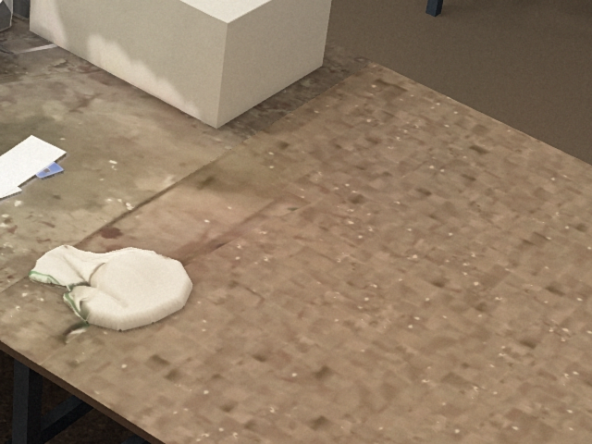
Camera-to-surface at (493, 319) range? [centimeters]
Roughly 307 centimetres.
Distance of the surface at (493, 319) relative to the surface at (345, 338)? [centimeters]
Roughly 28 centimetres in a straight line.
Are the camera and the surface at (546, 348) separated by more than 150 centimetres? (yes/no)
yes
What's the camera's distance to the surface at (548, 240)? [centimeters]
It's roughly 328 centimetres from the lens.
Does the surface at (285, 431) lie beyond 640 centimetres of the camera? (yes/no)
no
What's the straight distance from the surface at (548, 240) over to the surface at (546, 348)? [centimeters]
Roughly 32 centimetres.
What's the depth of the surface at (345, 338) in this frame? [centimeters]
The camera is 298 centimetres from the surface at (345, 338).
